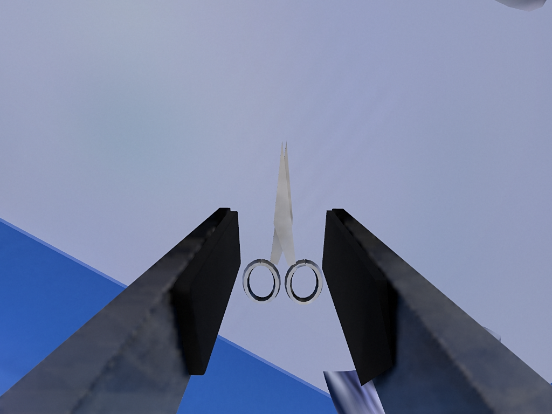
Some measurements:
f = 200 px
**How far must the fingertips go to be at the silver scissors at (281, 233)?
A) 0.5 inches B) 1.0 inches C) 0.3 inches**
B) 1.0 inches

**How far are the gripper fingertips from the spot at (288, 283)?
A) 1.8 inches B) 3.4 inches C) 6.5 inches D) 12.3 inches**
A) 1.8 inches

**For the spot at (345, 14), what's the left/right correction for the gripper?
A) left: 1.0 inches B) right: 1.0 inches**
B) right: 1.0 inches

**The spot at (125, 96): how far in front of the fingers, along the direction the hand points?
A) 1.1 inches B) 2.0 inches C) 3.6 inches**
A) 1.1 inches

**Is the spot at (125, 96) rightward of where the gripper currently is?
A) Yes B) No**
B) No

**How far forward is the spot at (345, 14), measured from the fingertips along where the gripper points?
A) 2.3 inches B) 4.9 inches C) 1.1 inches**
C) 1.1 inches

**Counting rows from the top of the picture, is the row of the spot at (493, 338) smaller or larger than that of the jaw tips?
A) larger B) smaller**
A) larger

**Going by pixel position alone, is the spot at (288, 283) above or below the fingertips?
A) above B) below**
B) below

